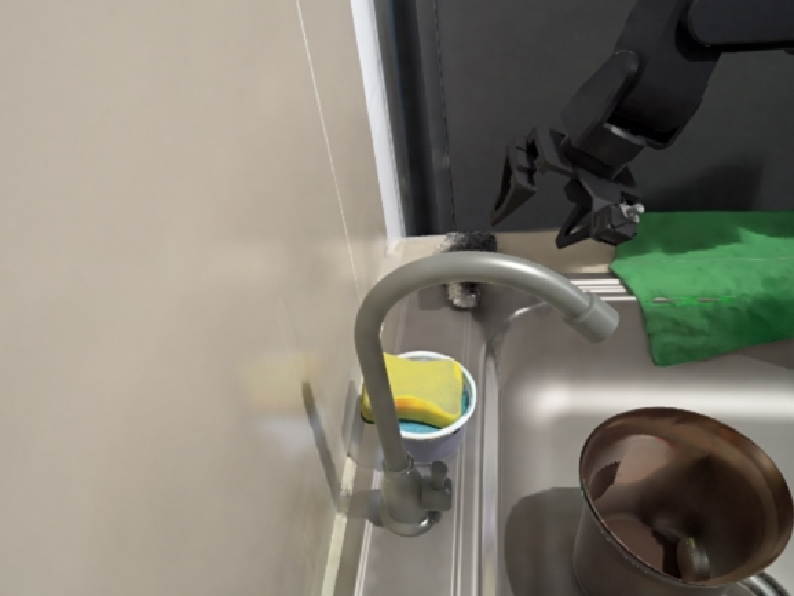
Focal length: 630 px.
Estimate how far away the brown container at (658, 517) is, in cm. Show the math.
True size ≈ 19.6 cm
Edges: (580, 585), (749, 439)
Size in the image = √((749 - 580)² + (585 - 439)²) = 223 px
Distance = focal length × true size / size in the image = 630 × 19.6 / 223 = 55.4 cm
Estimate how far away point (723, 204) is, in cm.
88.7
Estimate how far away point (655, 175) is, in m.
0.88
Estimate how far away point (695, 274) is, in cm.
68.4
